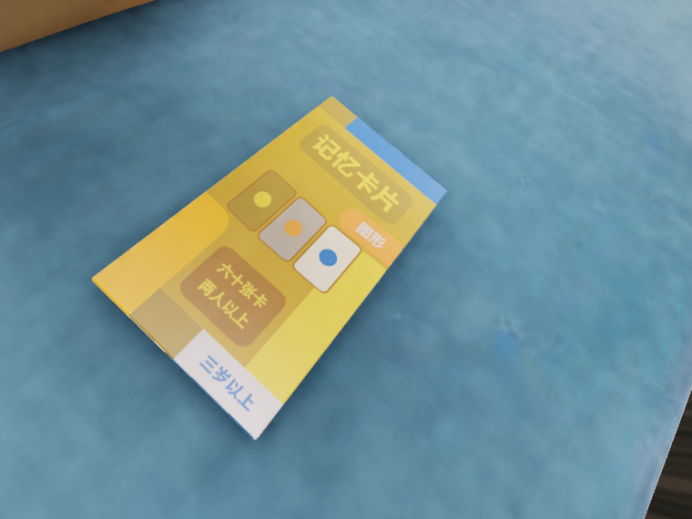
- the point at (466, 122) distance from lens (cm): 24.5
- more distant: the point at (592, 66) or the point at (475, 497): point at (592, 66)
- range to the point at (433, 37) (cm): 27.6
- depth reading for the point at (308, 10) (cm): 25.7
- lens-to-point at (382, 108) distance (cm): 23.2
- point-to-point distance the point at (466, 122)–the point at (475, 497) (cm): 22.2
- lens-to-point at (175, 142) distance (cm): 18.6
